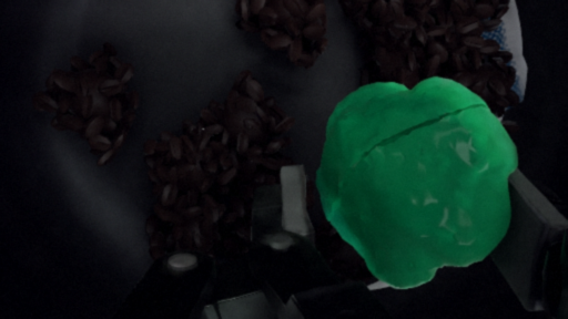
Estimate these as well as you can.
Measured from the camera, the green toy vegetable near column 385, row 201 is 0.143 m away.
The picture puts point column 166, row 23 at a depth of 0.256 m.
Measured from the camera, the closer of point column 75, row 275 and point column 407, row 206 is point column 407, row 206.
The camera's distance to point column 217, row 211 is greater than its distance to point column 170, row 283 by 0.141 m.
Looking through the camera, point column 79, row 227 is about 0.265 m away.
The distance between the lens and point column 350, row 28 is 0.261 m.
